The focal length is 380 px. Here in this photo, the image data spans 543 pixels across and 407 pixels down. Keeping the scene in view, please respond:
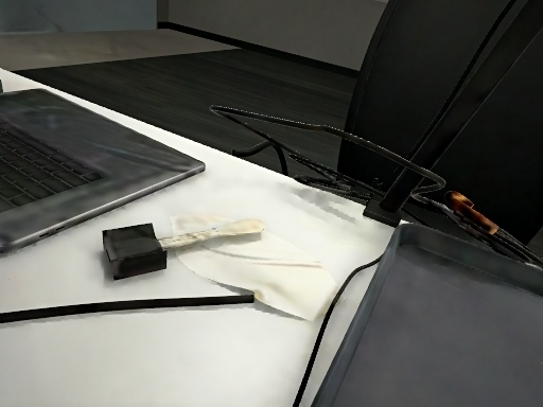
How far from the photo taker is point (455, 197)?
1.294 feet

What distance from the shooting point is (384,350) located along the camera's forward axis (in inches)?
11.58

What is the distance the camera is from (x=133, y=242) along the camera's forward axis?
34.1 cm

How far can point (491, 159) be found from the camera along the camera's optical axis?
83.1cm

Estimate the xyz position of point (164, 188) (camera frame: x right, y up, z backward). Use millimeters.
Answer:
(-126, 18, -454)

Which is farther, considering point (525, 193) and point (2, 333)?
point (525, 193)

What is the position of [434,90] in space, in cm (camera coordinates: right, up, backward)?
(35.8, 24.9, -84.6)

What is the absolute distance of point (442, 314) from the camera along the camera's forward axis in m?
0.340

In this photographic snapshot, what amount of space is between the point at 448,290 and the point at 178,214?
28.2 centimetres

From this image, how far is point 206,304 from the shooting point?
0.304 meters

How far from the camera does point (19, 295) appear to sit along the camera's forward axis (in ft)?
0.941

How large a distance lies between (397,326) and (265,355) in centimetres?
11.6

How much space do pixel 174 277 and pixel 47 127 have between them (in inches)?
13.21

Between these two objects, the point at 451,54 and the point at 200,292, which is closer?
the point at 200,292

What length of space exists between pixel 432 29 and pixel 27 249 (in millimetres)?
856

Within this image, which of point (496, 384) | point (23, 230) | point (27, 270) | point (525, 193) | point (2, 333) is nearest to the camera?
point (2, 333)

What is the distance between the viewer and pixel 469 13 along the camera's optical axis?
0.809 metres
